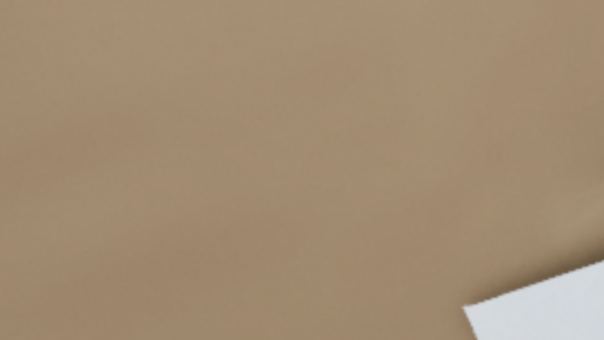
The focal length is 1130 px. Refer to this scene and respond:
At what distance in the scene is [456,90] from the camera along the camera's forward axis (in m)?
0.300

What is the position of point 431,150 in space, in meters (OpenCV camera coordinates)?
(0.035, -0.006, 0.306)

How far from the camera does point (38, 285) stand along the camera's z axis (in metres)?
0.291

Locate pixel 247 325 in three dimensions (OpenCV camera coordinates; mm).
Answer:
(-15, 43, 314)

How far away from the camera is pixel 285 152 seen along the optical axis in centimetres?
29.4

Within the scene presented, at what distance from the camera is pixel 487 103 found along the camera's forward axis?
1.000ft

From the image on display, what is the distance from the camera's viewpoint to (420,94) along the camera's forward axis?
0.298m

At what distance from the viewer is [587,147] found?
321mm

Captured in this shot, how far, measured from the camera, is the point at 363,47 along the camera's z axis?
0.942 ft

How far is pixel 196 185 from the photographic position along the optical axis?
291mm

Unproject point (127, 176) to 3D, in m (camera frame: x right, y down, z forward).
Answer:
(-0.042, 0.002, 0.285)

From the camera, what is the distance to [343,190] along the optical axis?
304 mm
